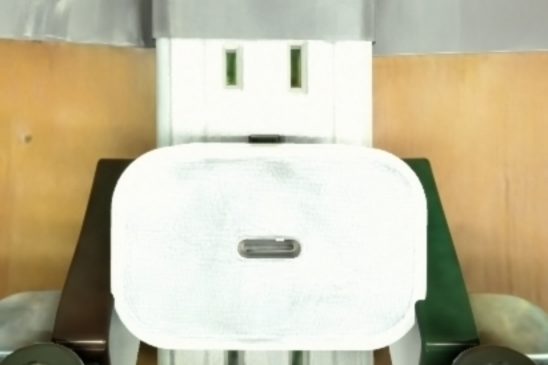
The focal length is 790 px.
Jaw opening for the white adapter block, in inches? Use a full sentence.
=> The breadth of the white adapter block is about 1.1 inches.
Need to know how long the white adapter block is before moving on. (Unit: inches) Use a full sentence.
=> The overall length of the white adapter block works out to 1.6 inches.
